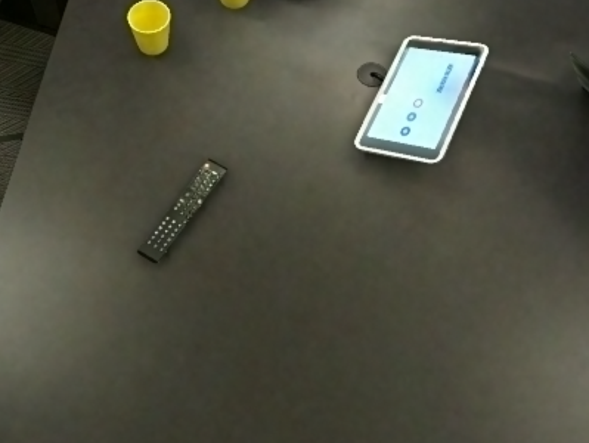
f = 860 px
(1) Find the depth of the white tablet at x=422, y=112.
1. 97 cm
2. 148 cm
3. 350 cm
4. 228 cm
Solution: 2
(2) how far between the spot at x=25, y=107 and the spot at x=253, y=268
1. 228 cm
2. 127 cm
Solution: 2
(3) Find the distance between the white tablet at x=422, y=112 and the remote control at x=173, y=229.
1. 10 cm
2. 22 cm
3. 47 cm
Solution: 3
(4) In this picture, how far from the camera is the spot at x=25, y=107?
1. 239 cm
2. 145 cm
3. 88 cm
4. 394 cm
Solution: 1
(5) Need depth of the spot at x=202, y=257 from the camera.
1. 141 cm
2. 241 cm
Solution: 1
